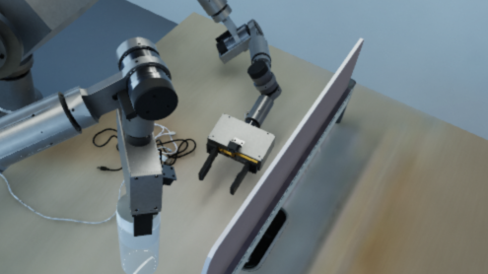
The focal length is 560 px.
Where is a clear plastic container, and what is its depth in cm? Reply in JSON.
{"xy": [137, 264], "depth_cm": 97.6}
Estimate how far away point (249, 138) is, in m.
1.341
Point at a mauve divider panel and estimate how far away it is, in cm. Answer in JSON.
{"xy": [218, 265], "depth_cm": 99.3}
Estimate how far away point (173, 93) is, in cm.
63.2
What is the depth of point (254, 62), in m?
1.399
